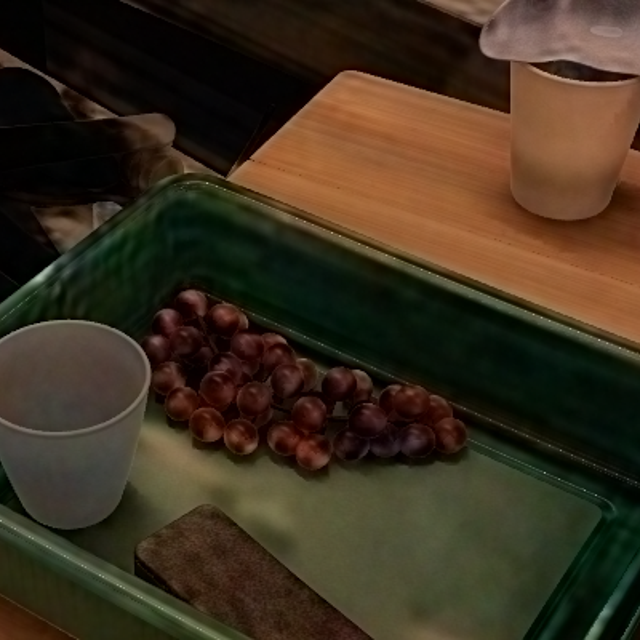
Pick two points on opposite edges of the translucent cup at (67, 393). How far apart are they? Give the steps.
Actual size: about 9.9 cm
Edge pixels: (41, 323), (112, 511)
Size in pixels = sqrt((112 - 41)^2 + (511 - 323)^2) = 201 px
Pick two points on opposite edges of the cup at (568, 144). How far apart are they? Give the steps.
Actual size: about 7.1 cm
Edge pixels: (510, 137), (628, 152)
Size in pixels = sqrt((628 - 510)^2 + (152 - 137)^2) = 119 px
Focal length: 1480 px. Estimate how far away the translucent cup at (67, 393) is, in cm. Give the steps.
Distance from the camera = focal length * actual size / size in pixels = 1480 * 9.9 / 201 = 72.9 cm
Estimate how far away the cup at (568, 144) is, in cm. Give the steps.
Distance from the camera = focal length * actual size / size in pixels = 1480 * 7.1 / 119 = 88.3 cm
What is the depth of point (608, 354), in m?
0.722
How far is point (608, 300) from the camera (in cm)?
87.0
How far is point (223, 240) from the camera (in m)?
0.852
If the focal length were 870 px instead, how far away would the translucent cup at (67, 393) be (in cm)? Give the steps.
Distance from the camera = focal length * actual size / size in pixels = 870 * 9.9 / 201 = 42.9 cm
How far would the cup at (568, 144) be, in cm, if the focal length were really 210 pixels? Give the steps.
Distance from the camera = focal length * actual size / size in pixels = 210 * 7.1 / 119 = 12.5 cm
